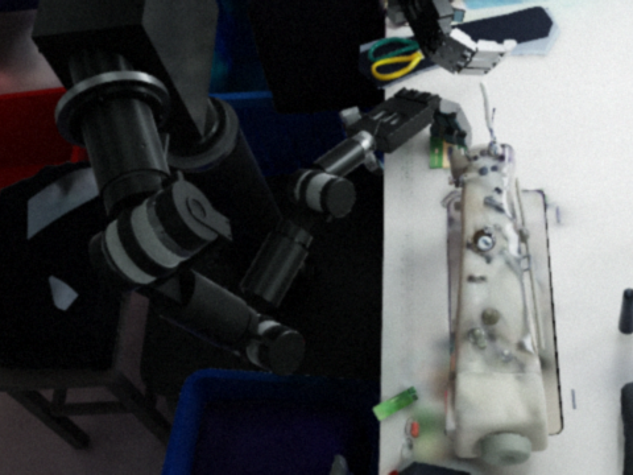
Judging by eye, the spot at column 615, row 283 is 181 cm from the camera.
Ranking the stool located at column 124, row 391 and the spot at column 590, row 418 by depth, the farther comes out as the stool located at column 124, row 391.
The green lighter located at column 391, row 409 and the stool located at column 124, row 391 are 82 cm apart.
Looking through the camera, the green lighter located at column 391, row 409 is about 177 cm away.
The distance from the camera to the sewing machine located at column 496, row 331 is 157 cm.
The spot at column 356, row 440 and the sewing machine located at column 496, row 331 are 59 cm apart.
Of the two, the spot at column 547, row 78 and the spot at column 206, row 1, the one nearest the camera is the spot at column 206, row 1.
